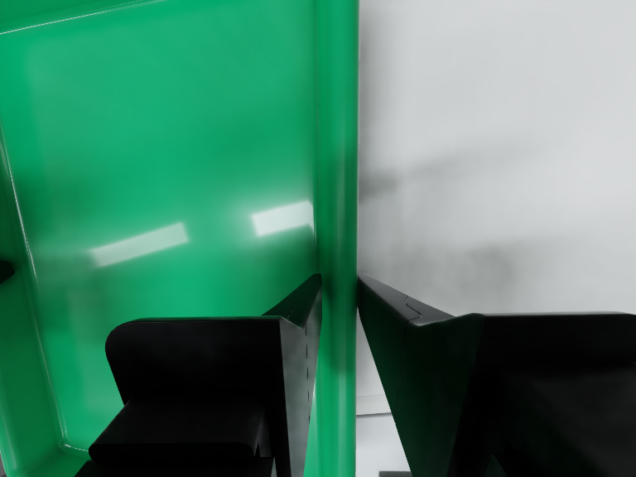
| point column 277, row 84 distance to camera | 108mm |
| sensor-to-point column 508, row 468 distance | 31mm |
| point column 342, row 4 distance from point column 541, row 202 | 156mm |
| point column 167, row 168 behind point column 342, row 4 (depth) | 47mm |
